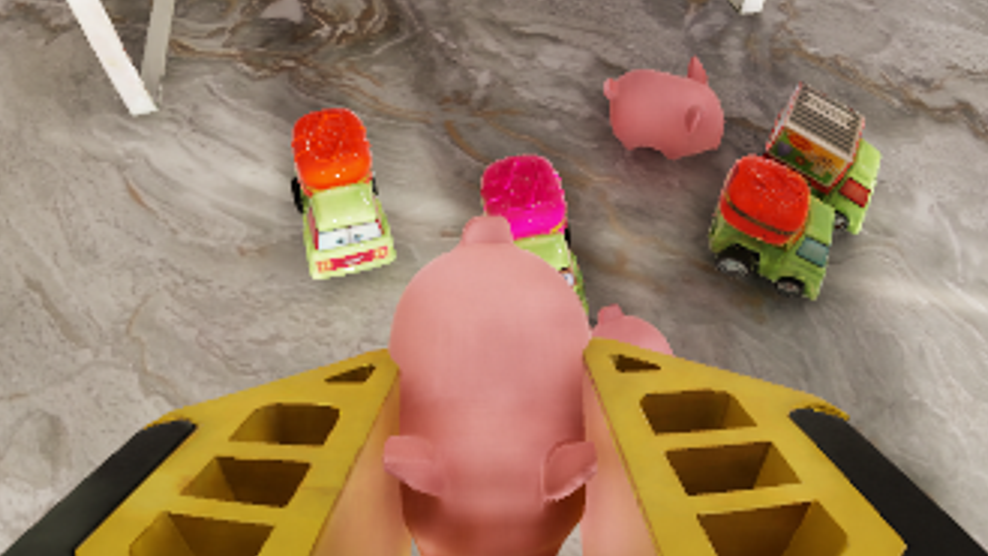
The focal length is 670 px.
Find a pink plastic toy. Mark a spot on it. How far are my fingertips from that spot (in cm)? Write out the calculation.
Where the fingertips would meet: pixel (490, 375), depth ≈ 9.6 cm
Pink plastic toy: pixel (515, 380), depth ≈ 7.9 cm
Forward = object depth − fingertip depth = 7.9 − 9.6 = -1.7 cm
Right of the fingertips ≈ 0.3 cm
Down from the fingertips ≈ -0.4 cm
Distance = √(forward² + right² + down²) = √((-1.7)² + 0.3² + (-0.4)²) = 1.8 cm
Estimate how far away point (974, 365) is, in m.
0.210
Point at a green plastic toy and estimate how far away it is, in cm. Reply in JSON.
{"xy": [761, 199], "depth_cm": 20.4}
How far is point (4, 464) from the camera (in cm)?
18.6
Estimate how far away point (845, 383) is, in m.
0.209
